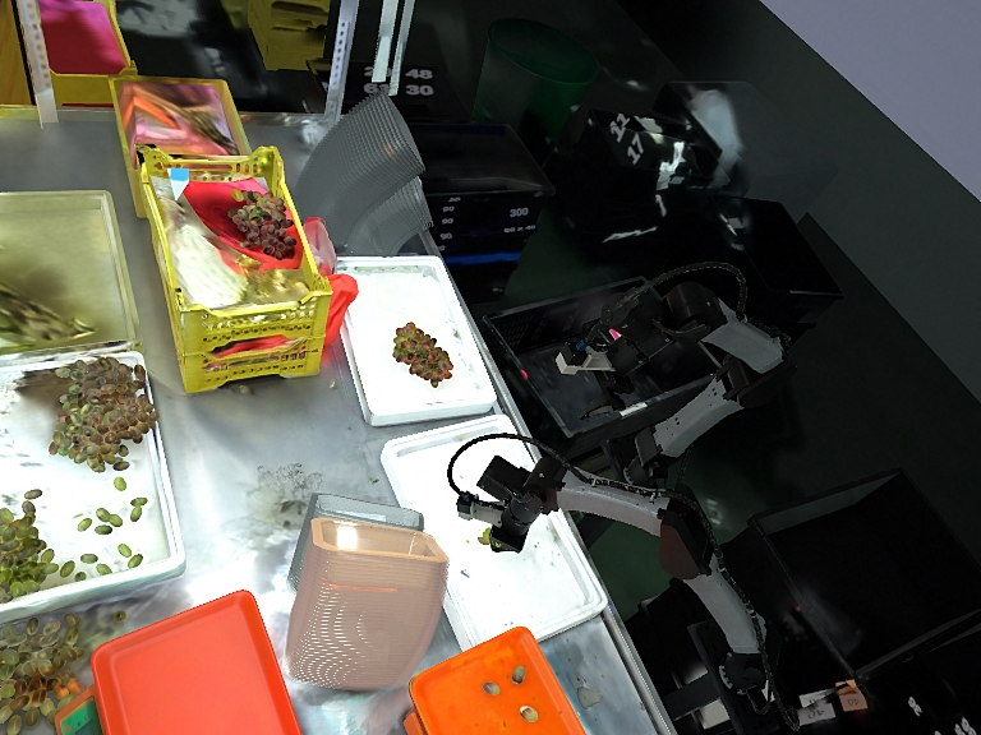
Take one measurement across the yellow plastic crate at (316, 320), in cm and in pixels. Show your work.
Physical size ≈ 28.8 cm
Opposite edges: (163, 256), (299, 221)
Size in the image = √((299 − 163)² + (256 − 221)²) = 140 px
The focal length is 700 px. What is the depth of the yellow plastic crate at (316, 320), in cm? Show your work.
Depth = focal length × physical size / size in the image = 700 × 28.8 / 140 = 144.0 cm
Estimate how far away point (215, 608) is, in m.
1.069
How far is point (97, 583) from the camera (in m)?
1.105
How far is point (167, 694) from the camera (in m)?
0.984
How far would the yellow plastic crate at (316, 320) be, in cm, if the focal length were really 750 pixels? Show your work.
Depth = focal length × physical size / size in the image = 750 × 28.8 / 140 = 154.3 cm
